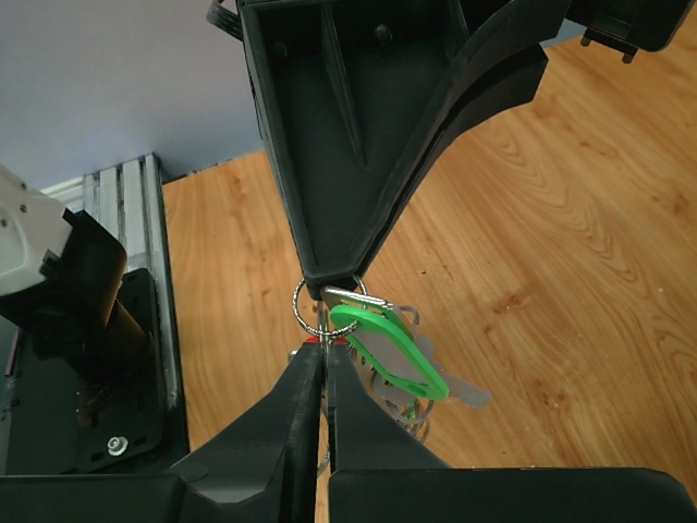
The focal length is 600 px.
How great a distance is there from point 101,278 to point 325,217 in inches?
12.76

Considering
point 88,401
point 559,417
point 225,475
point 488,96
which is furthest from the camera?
point 88,401

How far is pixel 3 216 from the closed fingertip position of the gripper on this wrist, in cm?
31.4

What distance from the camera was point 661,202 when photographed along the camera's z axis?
53.3 centimetres

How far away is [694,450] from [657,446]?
2.2cm

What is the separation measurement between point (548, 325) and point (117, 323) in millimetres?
345

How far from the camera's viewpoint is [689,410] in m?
0.411

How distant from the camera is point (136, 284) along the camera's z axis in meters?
0.579

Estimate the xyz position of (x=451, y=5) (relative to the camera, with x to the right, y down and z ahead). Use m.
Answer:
(0.030, -0.074, 0.173)

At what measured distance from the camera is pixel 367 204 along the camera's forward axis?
157mm

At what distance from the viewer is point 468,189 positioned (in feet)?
1.947

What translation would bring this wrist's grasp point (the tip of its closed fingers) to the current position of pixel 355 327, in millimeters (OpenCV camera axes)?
(8, -1, 6)

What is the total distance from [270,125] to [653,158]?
520 millimetres

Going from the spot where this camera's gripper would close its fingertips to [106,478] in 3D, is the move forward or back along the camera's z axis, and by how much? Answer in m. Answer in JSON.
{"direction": "back", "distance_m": 0.107}

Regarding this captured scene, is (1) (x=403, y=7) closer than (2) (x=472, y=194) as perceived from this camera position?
Yes

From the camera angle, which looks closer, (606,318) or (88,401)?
(606,318)

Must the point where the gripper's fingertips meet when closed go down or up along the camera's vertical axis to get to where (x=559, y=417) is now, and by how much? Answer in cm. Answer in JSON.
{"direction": "down", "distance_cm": 9.5}

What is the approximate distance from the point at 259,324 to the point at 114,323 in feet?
0.406

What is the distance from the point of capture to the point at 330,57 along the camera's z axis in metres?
0.169

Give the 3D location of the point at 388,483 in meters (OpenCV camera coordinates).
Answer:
(0.002, 0.013, 0.035)

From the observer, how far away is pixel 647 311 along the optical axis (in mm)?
466

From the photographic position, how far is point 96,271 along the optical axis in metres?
0.425

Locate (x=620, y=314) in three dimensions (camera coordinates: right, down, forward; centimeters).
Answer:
(21.4, 4.2, 47.0)

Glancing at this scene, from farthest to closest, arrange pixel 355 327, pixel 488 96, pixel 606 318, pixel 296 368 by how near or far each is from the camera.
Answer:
pixel 606 318, pixel 488 96, pixel 355 327, pixel 296 368

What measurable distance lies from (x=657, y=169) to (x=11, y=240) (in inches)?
21.21

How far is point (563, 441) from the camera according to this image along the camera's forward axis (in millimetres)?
415
